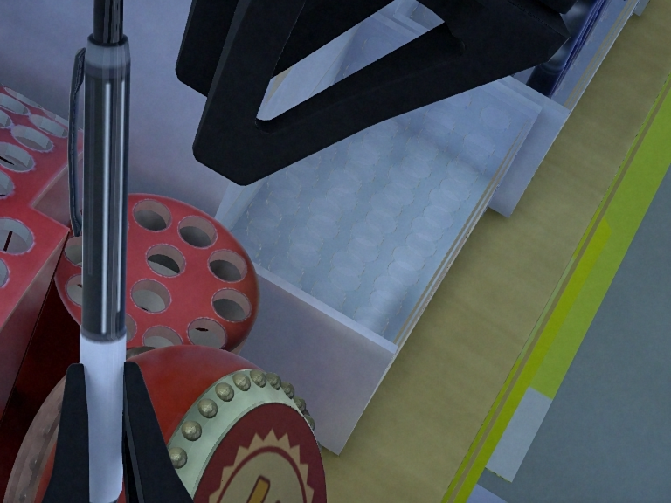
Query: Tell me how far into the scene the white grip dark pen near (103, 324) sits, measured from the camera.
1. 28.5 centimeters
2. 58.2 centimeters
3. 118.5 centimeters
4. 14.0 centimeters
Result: 2.
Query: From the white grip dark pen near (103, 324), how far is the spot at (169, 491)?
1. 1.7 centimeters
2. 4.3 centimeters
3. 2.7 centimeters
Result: 2.
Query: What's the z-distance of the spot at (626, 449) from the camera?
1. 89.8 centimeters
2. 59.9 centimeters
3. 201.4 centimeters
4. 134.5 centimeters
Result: 3.
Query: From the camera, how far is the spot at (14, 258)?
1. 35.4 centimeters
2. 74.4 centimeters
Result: 2.
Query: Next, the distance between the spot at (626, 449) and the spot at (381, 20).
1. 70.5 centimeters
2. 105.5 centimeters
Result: 2.
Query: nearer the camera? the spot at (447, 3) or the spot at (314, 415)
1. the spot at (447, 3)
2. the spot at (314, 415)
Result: 1.
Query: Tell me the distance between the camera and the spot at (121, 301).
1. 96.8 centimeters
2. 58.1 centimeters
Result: 2.
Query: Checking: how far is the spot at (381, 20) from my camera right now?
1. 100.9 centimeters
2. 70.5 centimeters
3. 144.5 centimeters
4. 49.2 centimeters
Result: 1.
